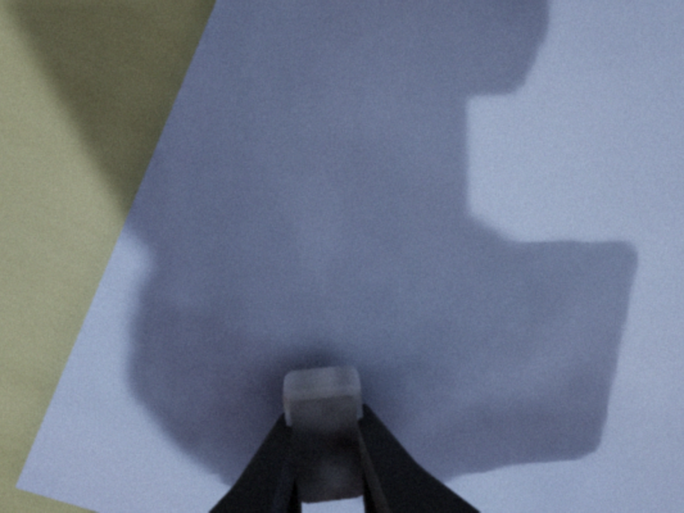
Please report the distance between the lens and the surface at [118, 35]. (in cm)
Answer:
Around 9 cm.
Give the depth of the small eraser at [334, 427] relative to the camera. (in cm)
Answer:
Around 9 cm.
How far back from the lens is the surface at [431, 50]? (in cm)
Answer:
Around 9 cm.
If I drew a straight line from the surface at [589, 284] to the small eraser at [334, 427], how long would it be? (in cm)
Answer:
Around 7 cm.
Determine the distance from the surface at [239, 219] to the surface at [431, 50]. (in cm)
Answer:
Around 5 cm.
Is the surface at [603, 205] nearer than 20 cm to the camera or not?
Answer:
Yep.
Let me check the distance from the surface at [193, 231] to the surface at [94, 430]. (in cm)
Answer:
Around 6 cm.
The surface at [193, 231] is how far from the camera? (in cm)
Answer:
Around 10 cm.
